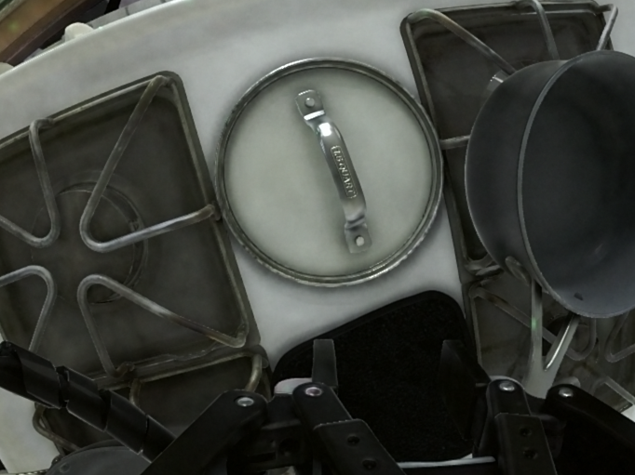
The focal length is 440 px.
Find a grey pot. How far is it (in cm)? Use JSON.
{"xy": [605, 165], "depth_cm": 28.3}
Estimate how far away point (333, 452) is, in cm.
8.6
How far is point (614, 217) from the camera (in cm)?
28.9
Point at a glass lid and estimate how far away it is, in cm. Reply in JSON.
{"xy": [351, 178], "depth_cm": 26.8}
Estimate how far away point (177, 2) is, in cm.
27.0
